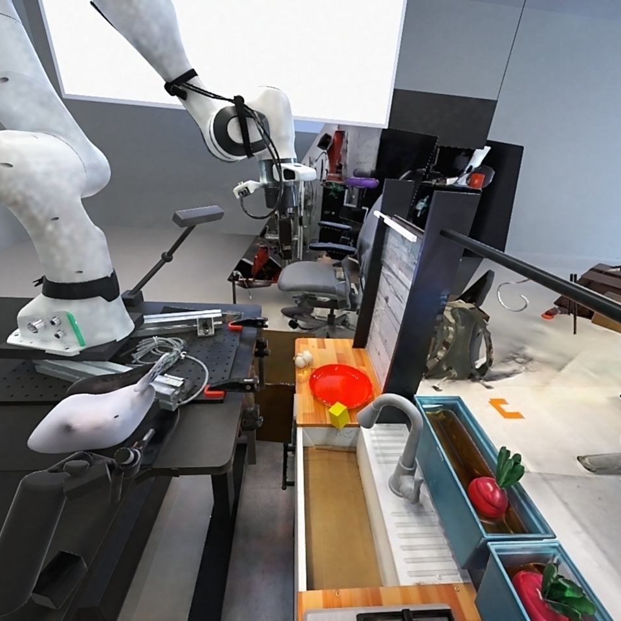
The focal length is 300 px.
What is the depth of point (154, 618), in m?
0.830
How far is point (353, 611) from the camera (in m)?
0.434
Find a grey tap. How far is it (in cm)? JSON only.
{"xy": [362, 418], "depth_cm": 59.1}
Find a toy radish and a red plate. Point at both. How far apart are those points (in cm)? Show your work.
Toy radish: at (493, 495), depth ≈ 44.9 cm
Red plate: at (354, 386), depth ≈ 88.2 cm
Offset across the image ≈ 16.2 cm
Depth offset = 88.2 - 44.9 = 43.3 cm
Straight-line distance = √(offset across the image² + depth offset²) = √(16.2² + 43.3²) = 46.2 cm
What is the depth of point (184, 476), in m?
1.198
